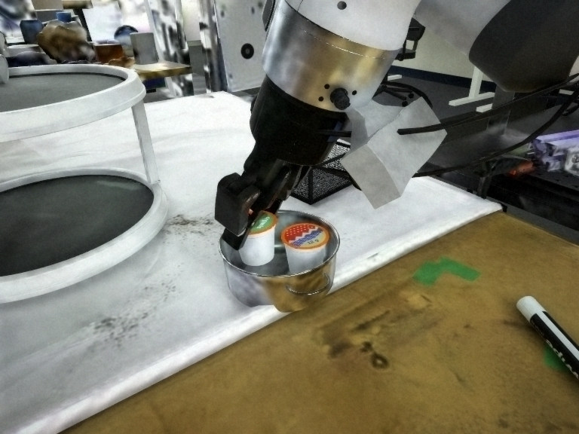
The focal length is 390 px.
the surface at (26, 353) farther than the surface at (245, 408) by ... 49 mm
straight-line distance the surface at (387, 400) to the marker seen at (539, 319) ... 161 mm
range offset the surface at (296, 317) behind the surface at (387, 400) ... 78 mm
